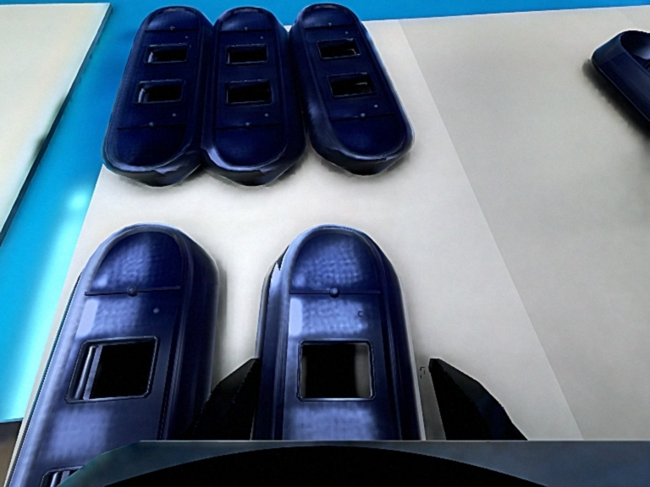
### Find the depth of the navy plastic housing at pixel (386, 124). Reply in plain English.
I'd estimate 16.6 centimetres.

### The surface at (574, 103) and the surface at (175, 167): which of them is farther from the lens? Reply in plain English.
The surface at (574, 103) is deeper.

### What's the 3D distance the navy plastic housing at pixel (386, 124) to the surface at (574, 103)? Reply in plain English.
About 14.3 centimetres, straight-line.

### From where the camera stands, is the surface at (509, 114) or the surface at (115, 424) closer? Reply in plain English.
The surface at (115, 424) is closer to the camera.

### By what amount is the surface at (467, 195) deeper than the surface at (103, 323)? Reply in plain English.
The surface at (467, 195) is 5.3 centimetres farther back.

### What's the distance to the surface at (548, 411) from the camera position? Reply in plain English.
Roughly 11.7 centimetres.

### What is the direct line distance between the surface at (115, 424) and the surface at (509, 114)? Reply in plain English.
The distance is about 25.7 centimetres.

